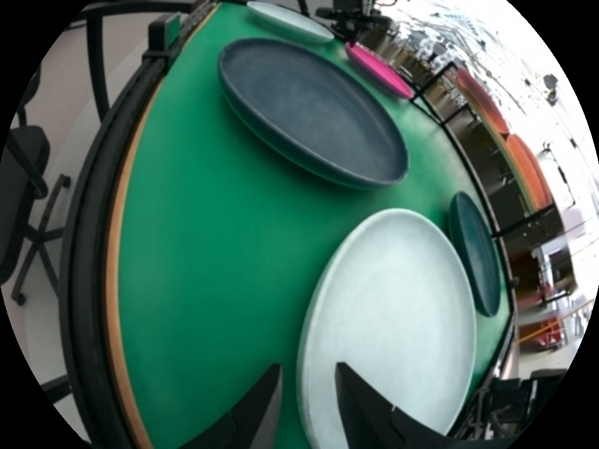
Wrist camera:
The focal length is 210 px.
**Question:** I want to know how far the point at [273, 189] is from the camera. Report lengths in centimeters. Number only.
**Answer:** 13.2

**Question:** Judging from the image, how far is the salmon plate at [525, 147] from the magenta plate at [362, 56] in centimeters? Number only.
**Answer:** 44.2

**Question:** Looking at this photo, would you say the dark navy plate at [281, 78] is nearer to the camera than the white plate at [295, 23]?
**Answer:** Yes

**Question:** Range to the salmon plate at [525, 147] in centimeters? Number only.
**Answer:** 22.9

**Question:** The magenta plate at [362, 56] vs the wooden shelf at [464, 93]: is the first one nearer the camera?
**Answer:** No

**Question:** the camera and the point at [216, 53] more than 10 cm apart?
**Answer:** Yes

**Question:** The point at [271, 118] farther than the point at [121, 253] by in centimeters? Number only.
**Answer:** 6.6

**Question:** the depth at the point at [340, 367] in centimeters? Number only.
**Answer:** 6.7

